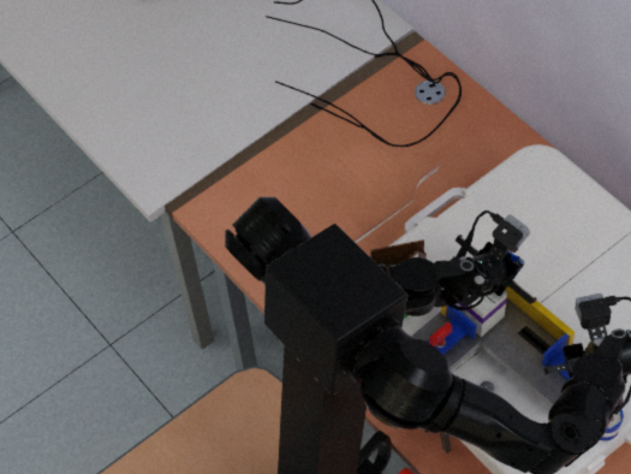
Estimate the camera's range to pixel column 539, row 160. Roughly is fine.
Answer: It's 2.5 meters away.
Which one is more distant from the lens: pixel column 274, row 270 or pixel column 484, row 27?
Answer: Farther: pixel column 484, row 27
What is the depth value of pixel column 257, row 107? Roughly is fine.
Answer: 2.9 meters from the camera.
Is the separation between pixel column 271, row 178 and the camera under 6 meters?
Answer: yes
